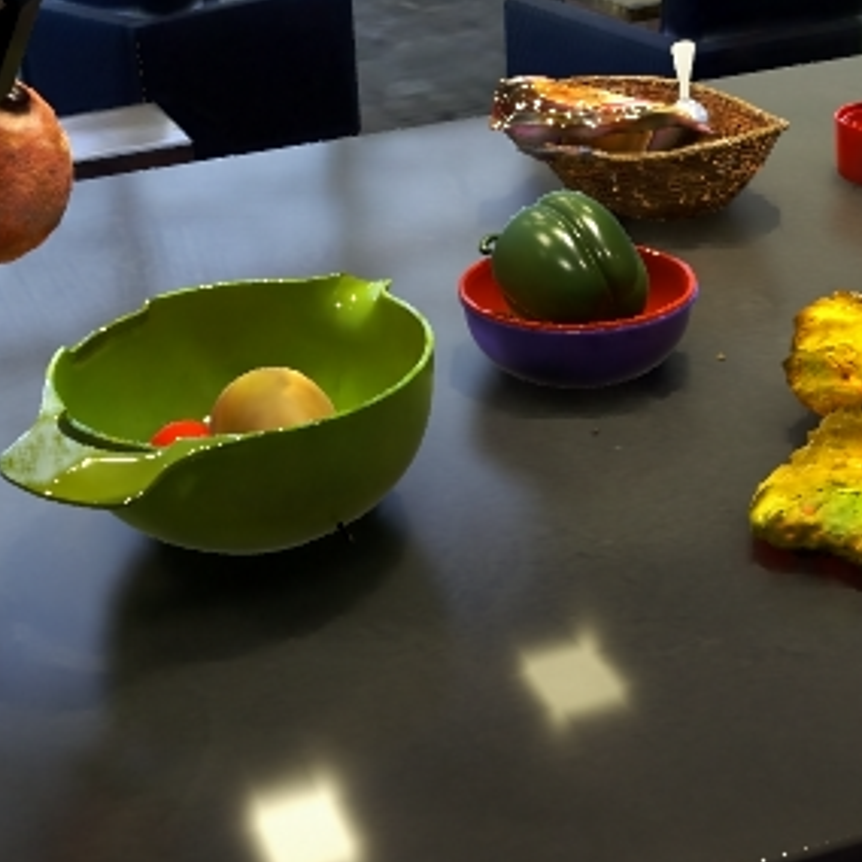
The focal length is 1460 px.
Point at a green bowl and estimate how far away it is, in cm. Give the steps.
Pixel: (235, 481)
Edges: (27, 432), (430, 404)
Apparent span = √((430 - 27)² + (432 - 404)²) = 404 px
True span ≈ 18.2 cm
Depth = focal length · true span / apparent span = 1460 · 18.2 / 404 = 65.8 cm
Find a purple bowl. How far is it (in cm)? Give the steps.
Pixel: (578, 365)
Edges: (482, 350), (685, 331)
Apparent span = √((685 - 482)² + (350 - 331)²) = 204 px
True span ≈ 11.3 cm
Depth = focal length · true span / apparent span = 1460 · 11.3 / 204 = 80.9 cm
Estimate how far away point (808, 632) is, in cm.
60.6
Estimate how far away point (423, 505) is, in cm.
73.2
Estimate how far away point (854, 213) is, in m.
1.06
